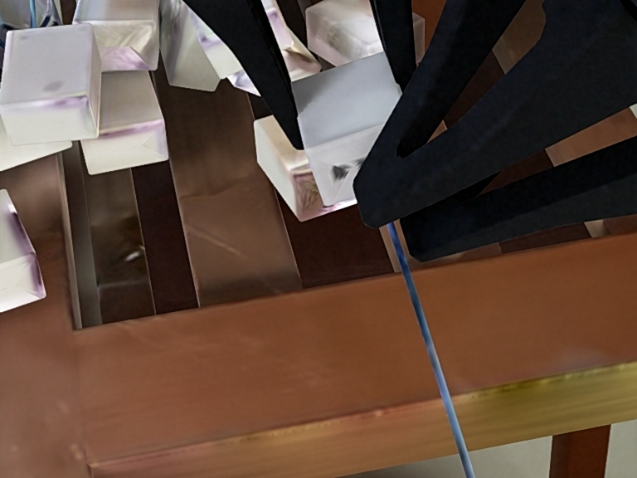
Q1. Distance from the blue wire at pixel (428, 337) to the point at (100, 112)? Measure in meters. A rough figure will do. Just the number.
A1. 0.19

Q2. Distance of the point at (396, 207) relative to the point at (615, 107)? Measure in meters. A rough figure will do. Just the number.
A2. 0.05

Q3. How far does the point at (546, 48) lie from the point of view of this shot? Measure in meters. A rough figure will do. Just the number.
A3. 0.26

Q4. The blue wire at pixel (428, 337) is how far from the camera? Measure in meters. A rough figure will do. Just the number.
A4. 0.28

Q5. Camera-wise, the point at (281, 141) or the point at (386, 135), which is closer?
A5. point at (386, 135)

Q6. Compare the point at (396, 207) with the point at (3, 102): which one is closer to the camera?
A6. point at (396, 207)

